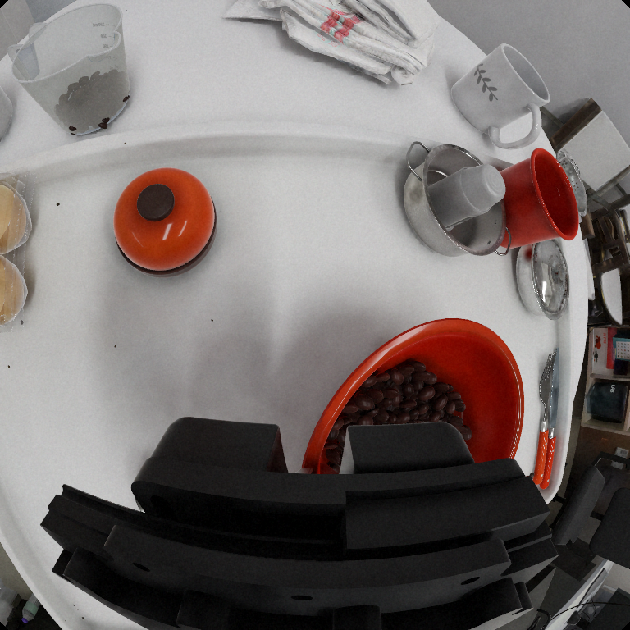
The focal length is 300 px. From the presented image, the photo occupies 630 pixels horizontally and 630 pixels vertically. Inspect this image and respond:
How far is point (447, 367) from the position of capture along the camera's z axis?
195mm

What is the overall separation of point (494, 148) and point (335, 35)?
0.761 feet

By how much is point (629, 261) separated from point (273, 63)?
1.47 metres

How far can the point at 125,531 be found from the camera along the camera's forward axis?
0.03m

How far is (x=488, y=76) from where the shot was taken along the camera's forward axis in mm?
212

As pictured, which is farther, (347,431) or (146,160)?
(146,160)

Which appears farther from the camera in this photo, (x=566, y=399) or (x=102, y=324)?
(x=566, y=399)

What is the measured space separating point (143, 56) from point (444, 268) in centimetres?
34.5

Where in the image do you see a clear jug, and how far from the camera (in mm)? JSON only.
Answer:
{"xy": [92, 71], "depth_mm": 106}

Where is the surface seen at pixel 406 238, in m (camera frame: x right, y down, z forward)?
(0.075, -0.063, 0.237)

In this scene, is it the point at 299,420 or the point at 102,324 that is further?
the point at 299,420

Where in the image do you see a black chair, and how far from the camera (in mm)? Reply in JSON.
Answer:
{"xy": [582, 495], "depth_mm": 877}

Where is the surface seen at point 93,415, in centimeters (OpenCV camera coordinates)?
(-15.4, 7.0, 16.3)

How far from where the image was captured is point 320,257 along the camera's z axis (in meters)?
0.21

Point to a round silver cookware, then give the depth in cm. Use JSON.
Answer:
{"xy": [525, 254], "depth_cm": 26.7}

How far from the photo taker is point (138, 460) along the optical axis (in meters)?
0.17

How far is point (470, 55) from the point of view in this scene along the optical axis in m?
0.30

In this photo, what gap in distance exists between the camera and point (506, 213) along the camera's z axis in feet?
0.75

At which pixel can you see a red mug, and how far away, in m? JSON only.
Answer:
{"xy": [547, 213], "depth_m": 0.188}

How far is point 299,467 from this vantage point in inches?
8.10

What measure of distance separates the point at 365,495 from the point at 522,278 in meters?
0.32

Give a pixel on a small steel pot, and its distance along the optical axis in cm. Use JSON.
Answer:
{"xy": [490, 229], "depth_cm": 23.7}
